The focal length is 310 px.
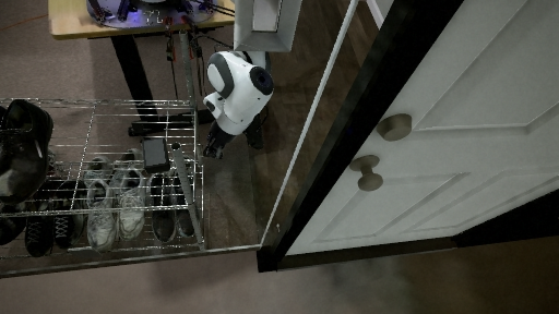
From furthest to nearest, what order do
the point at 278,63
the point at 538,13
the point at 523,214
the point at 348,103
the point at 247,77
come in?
the point at 278,63 > the point at 523,214 > the point at 247,77 > the point at 348,103 > the point at 538,13

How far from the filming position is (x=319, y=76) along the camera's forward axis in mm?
2116

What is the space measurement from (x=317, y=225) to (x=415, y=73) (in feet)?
2.327

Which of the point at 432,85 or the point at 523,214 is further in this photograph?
the point at 523,214

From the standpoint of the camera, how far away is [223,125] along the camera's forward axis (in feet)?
2.616

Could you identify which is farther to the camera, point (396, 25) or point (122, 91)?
point (122, 91)

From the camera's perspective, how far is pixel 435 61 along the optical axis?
1.392ft

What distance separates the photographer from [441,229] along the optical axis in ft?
4.641

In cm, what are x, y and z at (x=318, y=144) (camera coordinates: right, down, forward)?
(22.9, -7.4, 183.1)

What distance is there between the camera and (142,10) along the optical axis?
1.107 metres

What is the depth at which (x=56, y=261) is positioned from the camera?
4.316 feet

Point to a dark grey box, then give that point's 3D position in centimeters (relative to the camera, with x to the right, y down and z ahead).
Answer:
[154, 149], at (-38.4, -2.2, 95.2)

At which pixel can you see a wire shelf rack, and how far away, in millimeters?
[181,171], 750 millimeters

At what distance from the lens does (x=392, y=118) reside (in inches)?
20.70

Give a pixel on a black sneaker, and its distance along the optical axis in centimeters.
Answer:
(31,139), 88.3 centimeters

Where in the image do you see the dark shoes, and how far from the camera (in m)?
(167, 232), 1.246 m

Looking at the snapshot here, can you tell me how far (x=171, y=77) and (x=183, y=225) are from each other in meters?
1.037

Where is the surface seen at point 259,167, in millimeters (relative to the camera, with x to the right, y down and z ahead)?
(-110, 57, 1695)

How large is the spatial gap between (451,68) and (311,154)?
135.3cm

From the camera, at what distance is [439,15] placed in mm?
336

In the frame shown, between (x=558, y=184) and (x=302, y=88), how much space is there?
1377 millimetres
